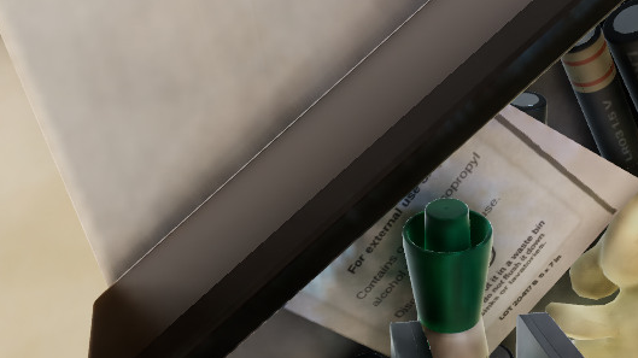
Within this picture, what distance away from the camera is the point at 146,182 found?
0.484 feet

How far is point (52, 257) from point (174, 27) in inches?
18.91

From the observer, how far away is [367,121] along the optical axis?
0.132m

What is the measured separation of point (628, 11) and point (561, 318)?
77mm

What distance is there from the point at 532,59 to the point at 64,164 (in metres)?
0.086

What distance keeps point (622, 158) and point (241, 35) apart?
104 mm

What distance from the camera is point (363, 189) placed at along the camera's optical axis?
0.106 m

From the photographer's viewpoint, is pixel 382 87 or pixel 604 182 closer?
pixel 382 87

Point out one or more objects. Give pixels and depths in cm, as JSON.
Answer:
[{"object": "battery", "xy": [630, 34], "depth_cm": 16.8}]

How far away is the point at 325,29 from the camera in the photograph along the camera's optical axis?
15.0 centimetres

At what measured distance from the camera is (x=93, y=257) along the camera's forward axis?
563 mm

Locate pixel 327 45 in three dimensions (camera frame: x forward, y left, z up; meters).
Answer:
(0.152, -0.002, 0.027)

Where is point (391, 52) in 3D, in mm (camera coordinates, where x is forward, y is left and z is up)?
(147, -14, 25)

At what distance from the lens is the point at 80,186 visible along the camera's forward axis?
14.2cm

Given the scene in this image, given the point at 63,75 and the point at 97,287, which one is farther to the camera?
the point at 97,287

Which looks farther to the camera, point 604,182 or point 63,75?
point 604,182

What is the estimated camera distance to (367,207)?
0.349ft

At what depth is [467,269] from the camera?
0.151 metres
